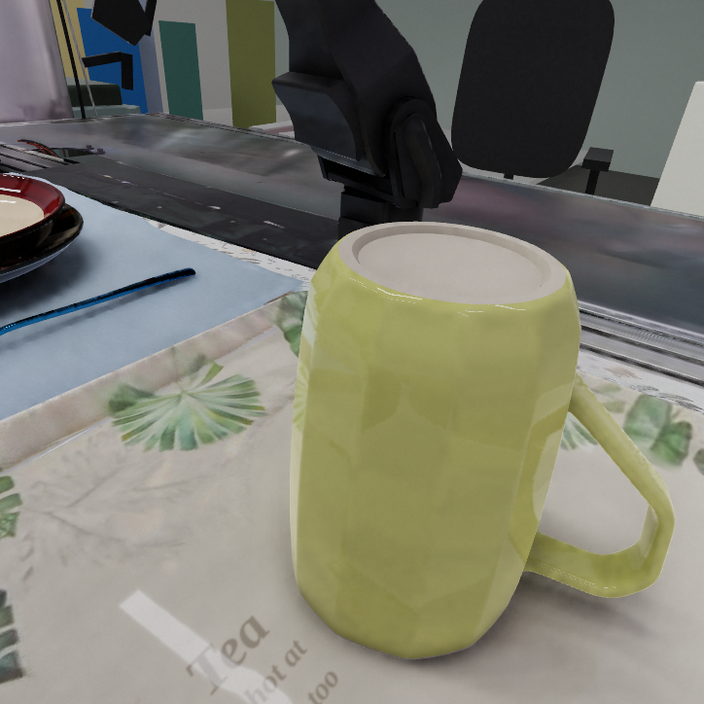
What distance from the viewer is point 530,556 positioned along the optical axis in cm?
16.4

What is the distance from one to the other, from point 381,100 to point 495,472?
0.753 feet

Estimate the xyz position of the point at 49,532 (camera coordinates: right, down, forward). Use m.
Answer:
(-0.110, 0.065, 0.186)

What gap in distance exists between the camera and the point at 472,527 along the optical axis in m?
0.127

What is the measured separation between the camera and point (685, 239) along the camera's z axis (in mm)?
585

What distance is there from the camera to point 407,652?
0.495ft

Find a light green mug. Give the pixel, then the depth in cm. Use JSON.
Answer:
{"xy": [441, 467], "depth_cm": 11.6}

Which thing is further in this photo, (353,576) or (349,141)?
(349,141)

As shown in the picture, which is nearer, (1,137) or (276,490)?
(276,490)

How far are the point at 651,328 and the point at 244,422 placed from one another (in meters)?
0.320

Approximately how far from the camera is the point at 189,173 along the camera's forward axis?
705 millimetres

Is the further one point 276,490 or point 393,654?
point 276,490

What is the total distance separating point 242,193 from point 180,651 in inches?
22.25

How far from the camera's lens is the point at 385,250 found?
0.450 ft

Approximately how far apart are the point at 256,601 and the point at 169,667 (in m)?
0.030

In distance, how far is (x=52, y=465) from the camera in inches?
8.48

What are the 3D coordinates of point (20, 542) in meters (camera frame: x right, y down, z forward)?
(-0.117, 0.067, 0.182)

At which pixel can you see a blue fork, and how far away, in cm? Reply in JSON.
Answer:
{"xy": [46, 315], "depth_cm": 31.3}

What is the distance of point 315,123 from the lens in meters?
0.303
